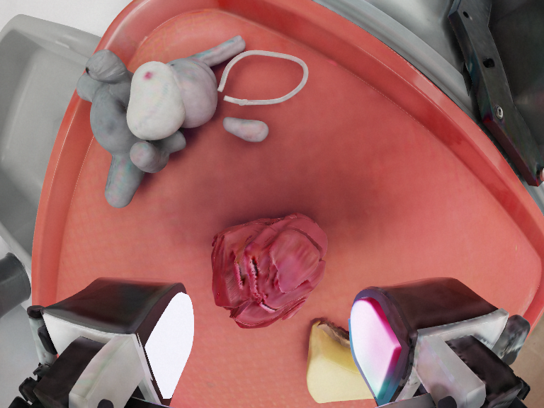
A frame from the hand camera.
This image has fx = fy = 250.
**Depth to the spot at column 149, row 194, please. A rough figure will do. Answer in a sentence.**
Along the camera's viewing axis, the spot at column 149, row 194 is 12 centimeters out.

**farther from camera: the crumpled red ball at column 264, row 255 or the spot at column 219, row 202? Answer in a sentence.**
Ranking the crumpled red ball at column 264, row 255 and the spot at column 219, row 202 by depth, the farther comes out as the spot at column 219, row 202.

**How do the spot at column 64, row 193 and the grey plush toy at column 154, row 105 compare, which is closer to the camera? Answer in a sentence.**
Of the spot at column 64, row 193 and the grey plush toy at column 154, row 105, the lower depth value goes to the grey plush toy at column 154, row 105.

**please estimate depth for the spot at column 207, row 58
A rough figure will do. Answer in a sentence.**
Looking through the camera, the spot at column 207, row 58 is about 9 centimeters away.

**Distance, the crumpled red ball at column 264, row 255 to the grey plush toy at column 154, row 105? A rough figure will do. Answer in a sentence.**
distance from the crumpled red ball at column 264, row 255 to the grey plush toy at column 154, row 105 is roughly 6 centimeters

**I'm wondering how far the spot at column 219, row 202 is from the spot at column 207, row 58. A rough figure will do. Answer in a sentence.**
Measured in 3D, the distance from the spot at column 207, row 58 to the spot at column 219, row 202 is 7 centimeters.

